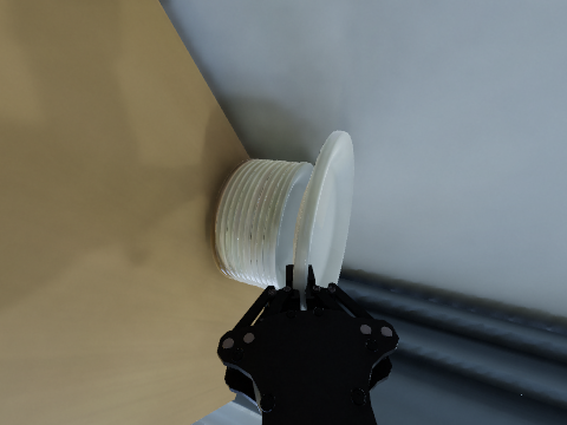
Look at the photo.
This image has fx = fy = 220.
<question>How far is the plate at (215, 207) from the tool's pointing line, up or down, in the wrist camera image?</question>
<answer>up by 0.6 cm</answer>
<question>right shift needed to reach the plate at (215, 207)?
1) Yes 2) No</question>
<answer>2)</answer>
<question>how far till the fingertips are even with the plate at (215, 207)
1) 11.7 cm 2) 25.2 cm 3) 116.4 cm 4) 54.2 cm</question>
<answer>1)</answer>
